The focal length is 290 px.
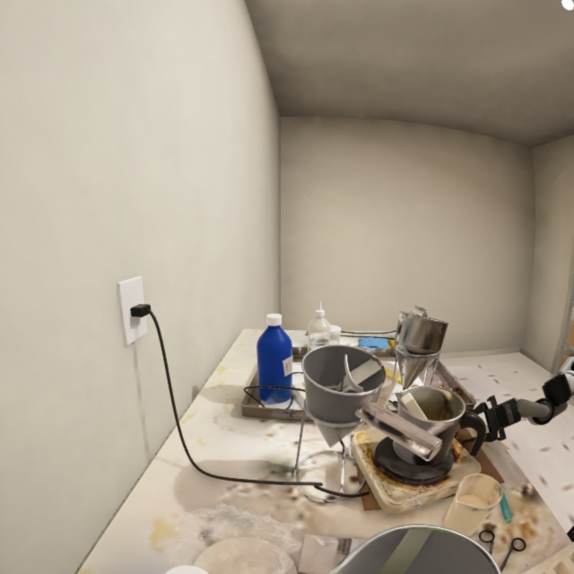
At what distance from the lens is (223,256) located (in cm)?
107.4

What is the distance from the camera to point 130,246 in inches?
18.85

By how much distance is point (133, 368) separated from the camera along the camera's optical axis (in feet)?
1.584

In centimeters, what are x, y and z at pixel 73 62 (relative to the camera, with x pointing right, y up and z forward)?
(-30.4, 31.9, 24.3)

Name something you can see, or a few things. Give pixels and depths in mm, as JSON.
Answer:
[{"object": "blue round container", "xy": [272, 371], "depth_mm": 702}, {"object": "steel funnel dispenser", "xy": [318, 402], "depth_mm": 392}, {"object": "small cream beaker", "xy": [465, 513], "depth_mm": 267}]

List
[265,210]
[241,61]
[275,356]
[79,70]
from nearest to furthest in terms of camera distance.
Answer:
[79,70]
[275,356]
[241,61]
[265,210]

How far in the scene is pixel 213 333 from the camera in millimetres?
959

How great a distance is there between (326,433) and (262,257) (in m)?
1.587

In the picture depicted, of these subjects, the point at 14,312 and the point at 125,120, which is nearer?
the point at 14,312

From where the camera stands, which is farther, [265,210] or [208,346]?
[265,210]

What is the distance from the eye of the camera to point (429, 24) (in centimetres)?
105.7

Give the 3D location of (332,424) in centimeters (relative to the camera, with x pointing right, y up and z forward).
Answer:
(6.6, -20.0, 38.6)

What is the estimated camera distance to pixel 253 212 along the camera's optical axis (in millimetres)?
1602

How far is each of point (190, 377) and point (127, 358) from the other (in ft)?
1.031

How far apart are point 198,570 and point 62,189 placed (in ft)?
1.433

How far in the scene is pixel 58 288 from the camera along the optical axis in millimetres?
304

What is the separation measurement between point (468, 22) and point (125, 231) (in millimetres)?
1993

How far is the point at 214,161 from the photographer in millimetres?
913
